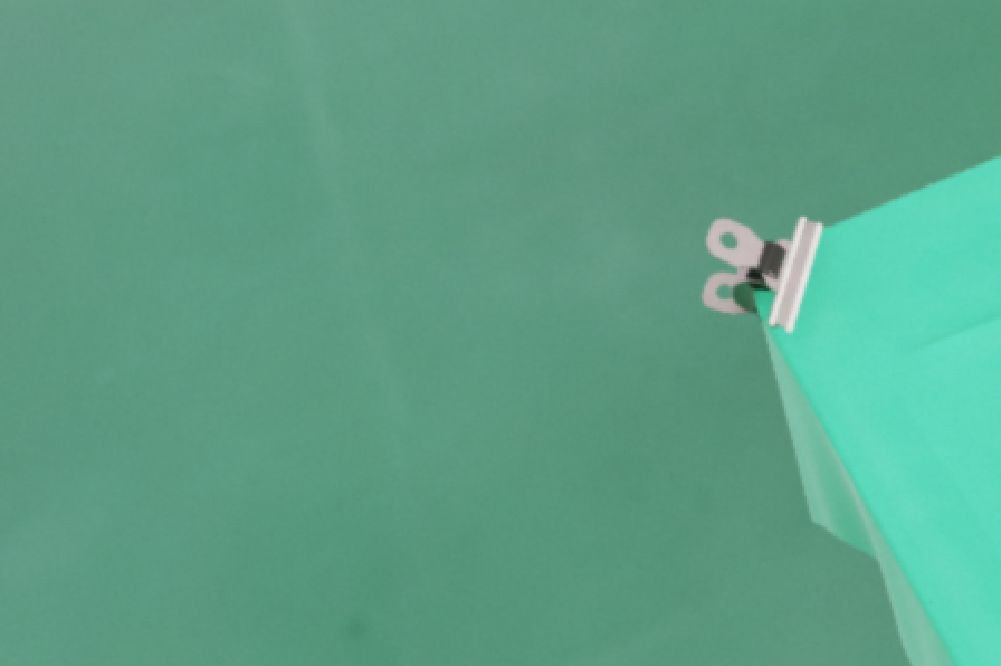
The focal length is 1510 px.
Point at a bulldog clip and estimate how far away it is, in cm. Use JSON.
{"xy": [763, 271], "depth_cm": 82.0}
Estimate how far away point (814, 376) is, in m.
0.783
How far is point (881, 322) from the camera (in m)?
0.801
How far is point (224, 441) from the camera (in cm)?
172.6
